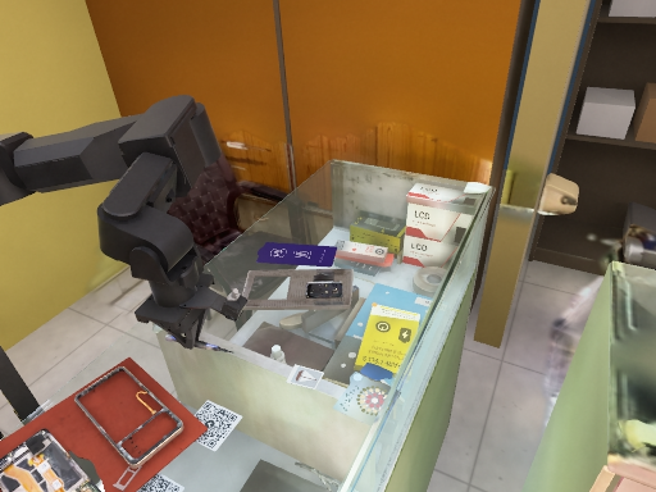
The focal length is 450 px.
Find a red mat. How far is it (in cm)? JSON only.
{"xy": [92, 442], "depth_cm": 59.3}
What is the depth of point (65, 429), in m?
0.61
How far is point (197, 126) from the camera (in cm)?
73.5
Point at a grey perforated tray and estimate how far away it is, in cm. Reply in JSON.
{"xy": [300, 286], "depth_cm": 83.3}
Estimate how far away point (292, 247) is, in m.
0.95
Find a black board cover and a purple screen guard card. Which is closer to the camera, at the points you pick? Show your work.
Black board cover: pixel (318, 286), depth ≈ 82.9 cm
Purple screen guard card: pixel (323, 253), depth ≈ 92.7 cm
Depths: 82.9 < 92.7
Closer: black board cover
